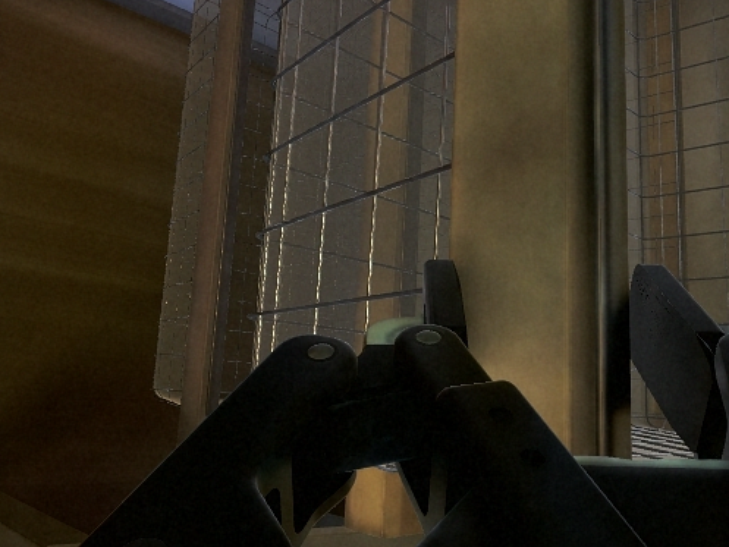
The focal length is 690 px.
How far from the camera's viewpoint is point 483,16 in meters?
0.170

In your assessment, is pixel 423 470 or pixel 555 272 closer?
pixel 423 470

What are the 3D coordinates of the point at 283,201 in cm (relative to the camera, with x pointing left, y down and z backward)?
(3.3, -2.9, -28.2)

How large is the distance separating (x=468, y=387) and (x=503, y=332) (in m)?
0.056

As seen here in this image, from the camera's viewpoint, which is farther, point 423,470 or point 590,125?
point 590,125

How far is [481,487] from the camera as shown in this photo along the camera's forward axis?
85mm

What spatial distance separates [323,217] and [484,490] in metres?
0.178

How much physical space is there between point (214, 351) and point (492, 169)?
18.00 inches

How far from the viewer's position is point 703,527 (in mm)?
81

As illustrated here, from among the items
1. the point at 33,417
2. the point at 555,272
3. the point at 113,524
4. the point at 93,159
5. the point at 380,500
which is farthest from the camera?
the point at 93,159

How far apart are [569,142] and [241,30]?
1.787ft

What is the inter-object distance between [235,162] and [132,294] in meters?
0.478

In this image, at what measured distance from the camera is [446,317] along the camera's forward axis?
0.433ft

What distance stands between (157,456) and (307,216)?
2.811 ft

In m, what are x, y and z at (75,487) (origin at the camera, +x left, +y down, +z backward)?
(0.385, 0.286, -0.939)

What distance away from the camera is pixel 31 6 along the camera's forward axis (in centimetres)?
95.8

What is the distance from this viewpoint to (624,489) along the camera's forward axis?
0.286 feet

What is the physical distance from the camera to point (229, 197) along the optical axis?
604 millimetres

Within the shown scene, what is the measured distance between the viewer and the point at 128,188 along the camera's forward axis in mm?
1025

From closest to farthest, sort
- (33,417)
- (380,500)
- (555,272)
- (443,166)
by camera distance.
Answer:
1. (555,272)
2. (443,166)
3. (380,500)
4. (33,417)

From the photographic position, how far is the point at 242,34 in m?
0.630

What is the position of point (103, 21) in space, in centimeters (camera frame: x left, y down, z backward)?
(38.3, -37.1, -102.3)

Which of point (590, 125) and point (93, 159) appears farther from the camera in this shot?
point (93, 159)
